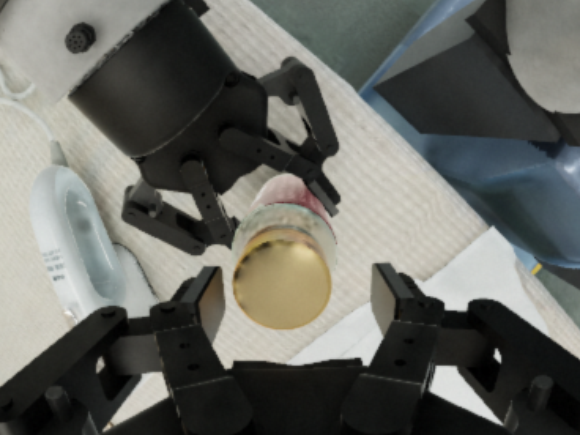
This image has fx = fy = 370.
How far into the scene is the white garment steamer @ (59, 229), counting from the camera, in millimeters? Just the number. 237
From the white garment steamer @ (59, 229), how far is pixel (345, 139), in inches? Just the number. 9.3
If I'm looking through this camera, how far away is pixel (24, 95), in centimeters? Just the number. 26.1
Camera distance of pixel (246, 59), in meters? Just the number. 0.283
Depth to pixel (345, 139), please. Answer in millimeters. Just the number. 298
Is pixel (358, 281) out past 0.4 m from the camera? No
